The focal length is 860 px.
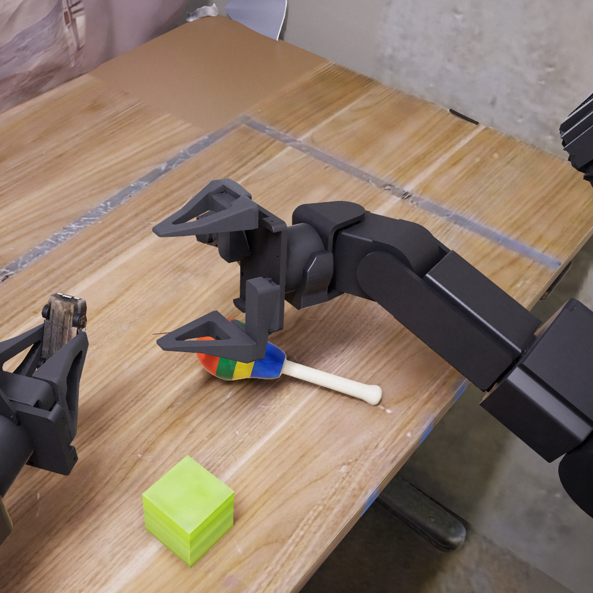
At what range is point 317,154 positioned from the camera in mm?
1161

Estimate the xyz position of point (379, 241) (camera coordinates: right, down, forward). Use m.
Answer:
(0.070, -0.047, 0.726)

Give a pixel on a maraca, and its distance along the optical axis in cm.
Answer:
[270, 369], 83.3 cm

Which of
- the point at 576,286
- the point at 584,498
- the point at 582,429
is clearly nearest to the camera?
the point at 582,429

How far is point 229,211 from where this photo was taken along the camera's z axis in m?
0.669

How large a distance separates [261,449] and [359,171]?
472mm

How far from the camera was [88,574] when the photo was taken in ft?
2.294

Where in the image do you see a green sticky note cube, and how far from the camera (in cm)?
(194, 494), 69.9 cm

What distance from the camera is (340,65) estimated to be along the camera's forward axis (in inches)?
52.92

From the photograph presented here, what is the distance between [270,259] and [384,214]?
385 mm

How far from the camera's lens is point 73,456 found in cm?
60.9

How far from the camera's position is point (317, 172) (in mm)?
1130

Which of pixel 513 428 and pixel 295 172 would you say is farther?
pixel 295 172

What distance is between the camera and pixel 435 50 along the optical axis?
4.080 ft

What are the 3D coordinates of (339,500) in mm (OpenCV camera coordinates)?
(39, 182, 767)

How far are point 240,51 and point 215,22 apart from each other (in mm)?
106

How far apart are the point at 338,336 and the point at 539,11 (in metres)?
0.533

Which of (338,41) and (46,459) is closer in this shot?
(46,459)

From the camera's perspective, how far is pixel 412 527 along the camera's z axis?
5.668ft
